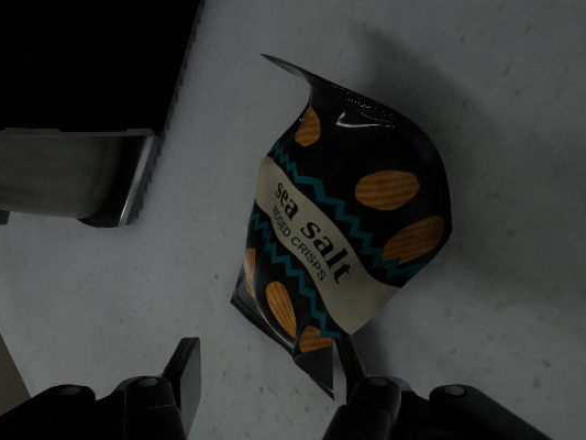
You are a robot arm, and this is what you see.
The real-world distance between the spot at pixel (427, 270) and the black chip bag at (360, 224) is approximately 48 mm.
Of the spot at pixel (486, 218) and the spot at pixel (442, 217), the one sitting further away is the spot at pixel (486, 218).
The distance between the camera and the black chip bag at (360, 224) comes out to 220 mm.
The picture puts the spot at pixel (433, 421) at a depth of 130 mm.
